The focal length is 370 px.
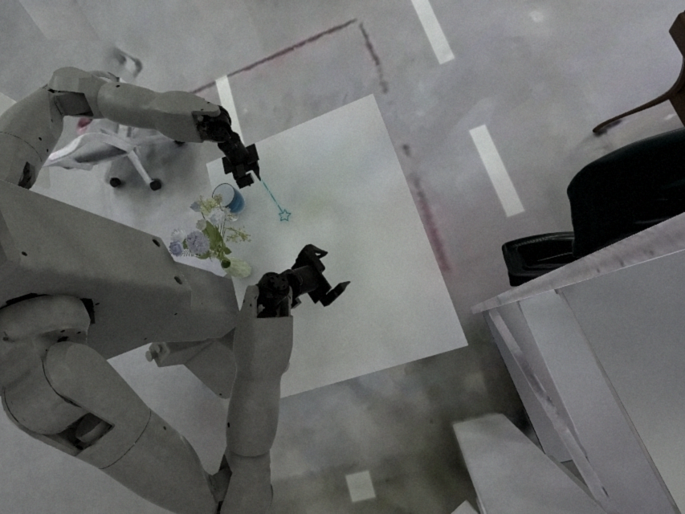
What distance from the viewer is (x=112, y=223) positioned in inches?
30.04

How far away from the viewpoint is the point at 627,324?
0.690 m

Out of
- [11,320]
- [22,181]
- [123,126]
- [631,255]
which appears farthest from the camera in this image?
[123,126]

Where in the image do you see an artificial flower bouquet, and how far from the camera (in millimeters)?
[212,242], 951 millimeters

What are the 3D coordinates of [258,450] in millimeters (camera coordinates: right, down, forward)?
(-167, 379, 713)

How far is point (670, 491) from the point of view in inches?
25.03

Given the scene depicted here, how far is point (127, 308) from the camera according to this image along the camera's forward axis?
0.752 m

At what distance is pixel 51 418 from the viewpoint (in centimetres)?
51.9

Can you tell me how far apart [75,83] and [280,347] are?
85.1cm

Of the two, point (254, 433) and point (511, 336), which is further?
point (511, 336)

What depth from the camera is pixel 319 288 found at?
810 millimetres

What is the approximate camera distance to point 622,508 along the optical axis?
0.984 m

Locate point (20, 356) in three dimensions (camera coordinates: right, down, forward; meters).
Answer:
(-0.483, 0.150, 0.522)

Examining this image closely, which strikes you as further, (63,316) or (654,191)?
(63,316)

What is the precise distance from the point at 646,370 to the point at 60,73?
1433 millimetres

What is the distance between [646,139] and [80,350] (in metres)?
0.848

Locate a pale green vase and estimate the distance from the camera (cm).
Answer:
(238, 270), 104.6 cm

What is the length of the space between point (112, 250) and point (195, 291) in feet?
1.176

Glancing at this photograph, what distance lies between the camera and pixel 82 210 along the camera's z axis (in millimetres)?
697
